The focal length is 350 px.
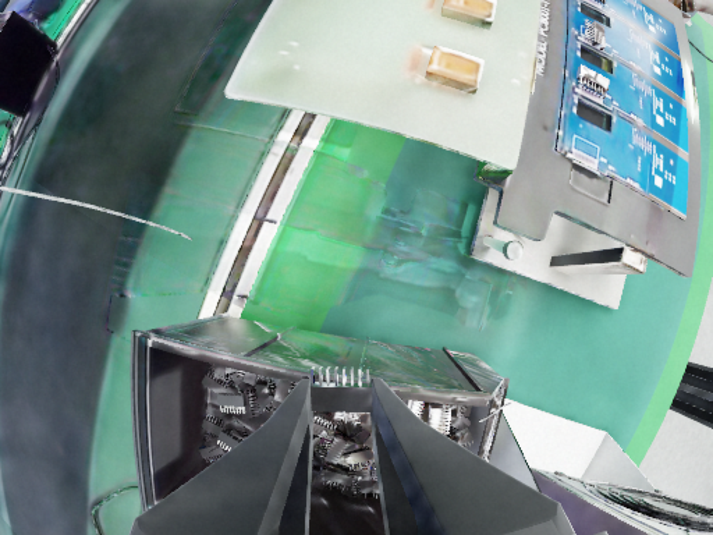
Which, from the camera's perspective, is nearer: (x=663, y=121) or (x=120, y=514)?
(x=663, y=121)

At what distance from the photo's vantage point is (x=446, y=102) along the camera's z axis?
5.61 inches

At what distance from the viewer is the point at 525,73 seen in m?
0.139

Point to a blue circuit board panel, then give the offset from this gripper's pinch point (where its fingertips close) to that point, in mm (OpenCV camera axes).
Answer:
(619,153), offset (157, -107, 45)

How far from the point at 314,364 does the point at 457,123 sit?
140 millimetres

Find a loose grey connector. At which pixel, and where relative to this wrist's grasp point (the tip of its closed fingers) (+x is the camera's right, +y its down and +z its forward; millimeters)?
[341, 399], offset (1, 0, -5)

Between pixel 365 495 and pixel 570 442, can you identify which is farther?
pixel 570 442

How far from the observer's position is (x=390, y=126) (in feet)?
0.473

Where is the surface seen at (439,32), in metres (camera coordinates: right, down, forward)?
(0.041, -0.117, 0.144)

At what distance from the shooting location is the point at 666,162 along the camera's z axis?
0.152 m

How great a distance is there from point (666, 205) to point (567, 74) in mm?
100

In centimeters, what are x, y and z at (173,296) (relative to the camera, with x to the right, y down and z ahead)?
(-17.6, 2.7, 30.3)

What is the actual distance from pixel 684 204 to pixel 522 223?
0.127 meters

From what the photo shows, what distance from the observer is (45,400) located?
1.039 feet

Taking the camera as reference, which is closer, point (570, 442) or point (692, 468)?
point (570, 442)

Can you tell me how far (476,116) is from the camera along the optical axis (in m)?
0.141

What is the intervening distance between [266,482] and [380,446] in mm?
52

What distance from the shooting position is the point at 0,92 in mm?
263

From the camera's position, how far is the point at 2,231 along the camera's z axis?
330 mm
